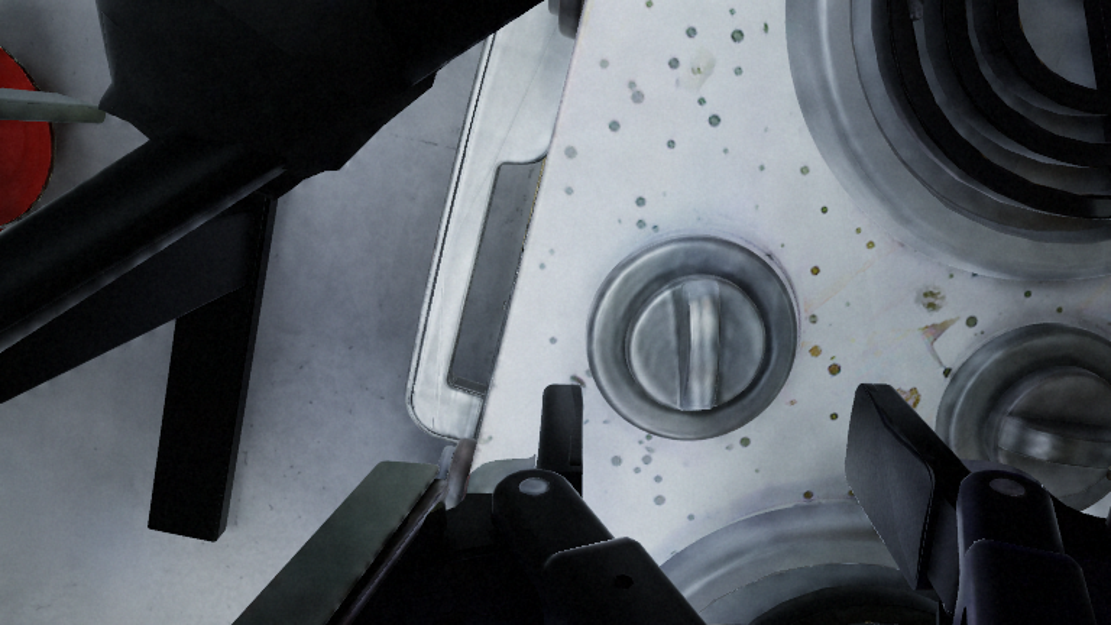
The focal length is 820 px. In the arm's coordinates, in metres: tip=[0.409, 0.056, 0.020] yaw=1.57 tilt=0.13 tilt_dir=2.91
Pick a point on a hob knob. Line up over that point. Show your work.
Hob knob: at (702, 314)
Where the gripper would land: (690, 382)
Error right in the image ≈ 0.002 m
Error up in the image ≈ 0.016 m
Image right, in the arm's axes = (cos(yaw), sin(yaw)) = (cos(1.57), sin(1.57)) = (0.001, 1.000)
Image up, in the arm's axes = (-sin(yaw), cos(yaw)) = (-1.000, 0.001)
Move = error right × image right + error up × image up = 0.002 × (0.001, 1.000) + 0.016 × (-1.000, 0.001) = (-0.016, 0.002) m
New position = tip + move = (0.409, 0.056) + (-0.016, 0.002) = (0.393, 0.058) m
Length of the move = √((-0.016)² + 0.002²) = 0.016 m
Lined up before the move (within 0.02 m)? 0.016 < 0.02, so yes
